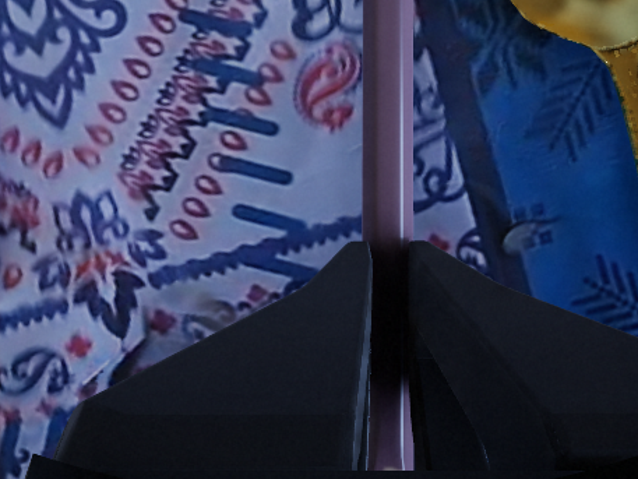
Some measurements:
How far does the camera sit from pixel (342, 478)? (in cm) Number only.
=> 5.4
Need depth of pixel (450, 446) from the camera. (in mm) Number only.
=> 114
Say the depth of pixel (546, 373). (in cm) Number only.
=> 6.7
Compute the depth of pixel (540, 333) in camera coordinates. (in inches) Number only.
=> 3.1
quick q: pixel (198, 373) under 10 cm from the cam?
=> Yes.
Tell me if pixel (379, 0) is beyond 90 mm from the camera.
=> Yes.
